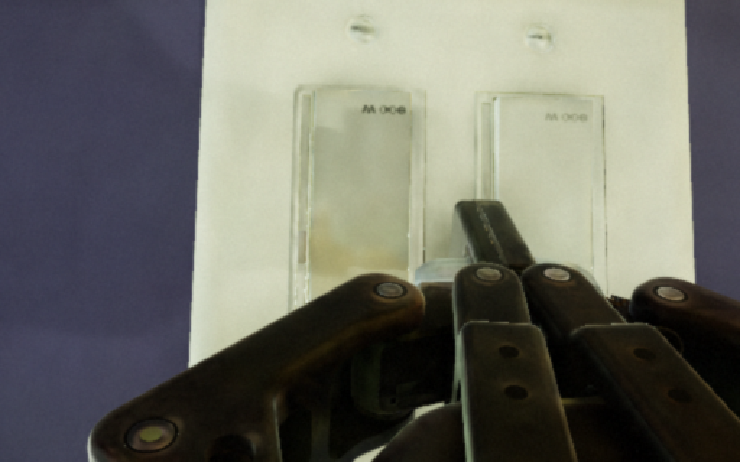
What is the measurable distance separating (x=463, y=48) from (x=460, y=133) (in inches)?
0.89

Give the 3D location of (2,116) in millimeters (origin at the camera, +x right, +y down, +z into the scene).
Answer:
(-92, -29, 180)

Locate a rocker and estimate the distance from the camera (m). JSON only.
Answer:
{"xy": [379, 130], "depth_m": 0.178}

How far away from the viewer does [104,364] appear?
174 millimetres

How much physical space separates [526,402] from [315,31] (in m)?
0.125

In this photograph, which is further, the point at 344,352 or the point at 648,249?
the point at 648,249

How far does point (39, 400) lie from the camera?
172 mm

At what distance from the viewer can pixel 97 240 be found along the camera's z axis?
178mm

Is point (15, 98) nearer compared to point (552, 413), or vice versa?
point (552, 413)

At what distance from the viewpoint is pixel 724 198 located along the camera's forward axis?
193mm

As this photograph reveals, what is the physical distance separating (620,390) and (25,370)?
5.53 inches

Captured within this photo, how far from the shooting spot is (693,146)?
0.195 m

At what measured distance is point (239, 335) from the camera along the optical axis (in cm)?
17.4

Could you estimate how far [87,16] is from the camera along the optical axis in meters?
0.186

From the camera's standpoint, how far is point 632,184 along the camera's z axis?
18.4 cm

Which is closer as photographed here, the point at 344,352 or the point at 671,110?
the point at 344,352

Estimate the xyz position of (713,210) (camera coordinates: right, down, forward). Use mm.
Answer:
(92, -6, 193)

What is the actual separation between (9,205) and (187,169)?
44mm
